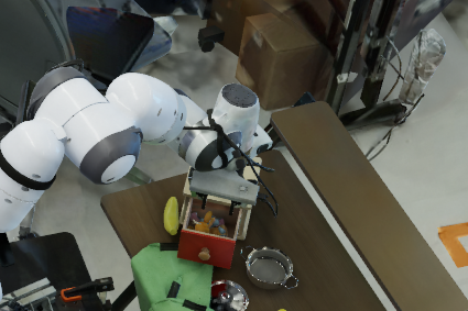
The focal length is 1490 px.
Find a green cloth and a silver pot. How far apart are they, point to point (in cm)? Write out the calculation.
Green cloth: at (182, 292), depth ~ 310.9 cm
Silver pot: at (270, 268), depth ~ 319.2 cm
Difference across the image ~ 19.3 cm
Depth difference = 319.2 - 310.9 = 8.3 cm
Total distance = sqrt(difference across the image**2 + depth difference**2) = sqrt(19.3**2 + 8.3**2) = 21.0 cm
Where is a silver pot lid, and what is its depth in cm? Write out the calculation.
Location: (234, 299)
Edge pixels: (210, 298), (247, 298)
Apparent span = 247 - 210 = 37 px
Physical span ~ 7.9 cm
Distance = focal length * physical span / apparent span = 1490 * 7.9 / 37 = 318.1 cm
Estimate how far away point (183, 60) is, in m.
4.574
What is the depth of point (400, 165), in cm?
443.1
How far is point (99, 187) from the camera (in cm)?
420.0
